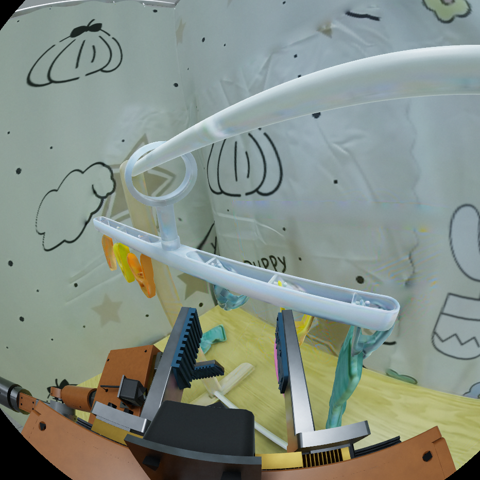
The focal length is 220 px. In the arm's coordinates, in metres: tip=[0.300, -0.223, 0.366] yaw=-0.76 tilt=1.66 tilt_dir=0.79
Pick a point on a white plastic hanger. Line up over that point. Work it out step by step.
White plastic hanger: at (221, 274)
Spot straight below the gripper: (289, 445)
Gap right in the image ≈ -0.013 m
Gap up in the image ≈ 0.043 m
Image right, in the arm's axes = (cos(yaw), sin(yaw)) = (cos(-0.76), sin(-0.76)) = (0.725, -0.689)
Image up, in the arm's axes = (-sin(yaw), cos(yaw)) = (0.689, 0.725)
Move = gap right * image right + gap up * image up = -0.013 * (0.725, -0.689) + 0.043 * (0.689, 0.725) = (0.020, 0.040) m
New position = tip + move = (0.300, -0.223) + (0.020, 0.040) = (0.320, -0.183) m
Distance to move = sqrt(0.020^2 + 0.040^2) = 0.045 m
Already lined up (within 0.02 m)? 0.045 >= 0.02, so no
